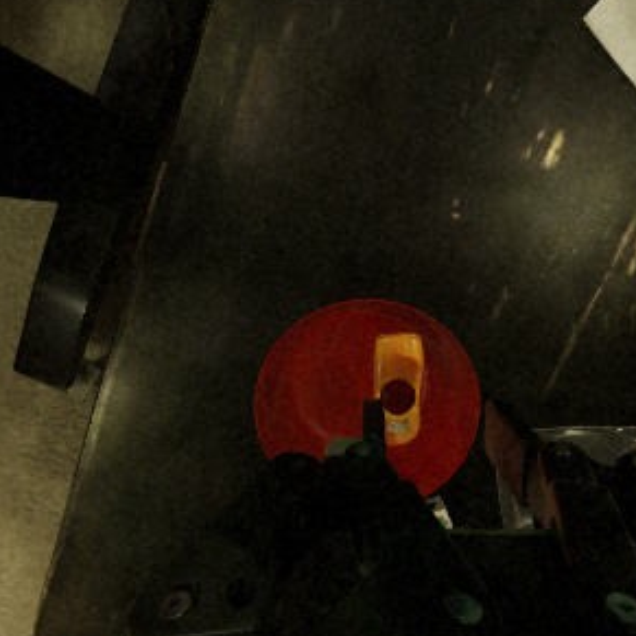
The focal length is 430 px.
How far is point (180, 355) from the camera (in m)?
0.266
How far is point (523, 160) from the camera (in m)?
0.246
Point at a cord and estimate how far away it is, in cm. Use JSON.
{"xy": [173, 31], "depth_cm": 33.5}
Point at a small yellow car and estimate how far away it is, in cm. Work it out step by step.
Pixel: (390, 352)
Opposite edges: (398, 334), (398, 443)
Apparent size = 443 - 334 = 109 px
Real size ≈ 7.0 cm
Depth = focal length × real size / apparent size = 430 × 7.0 / 109 = 27.6 cm
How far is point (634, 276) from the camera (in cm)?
26.2
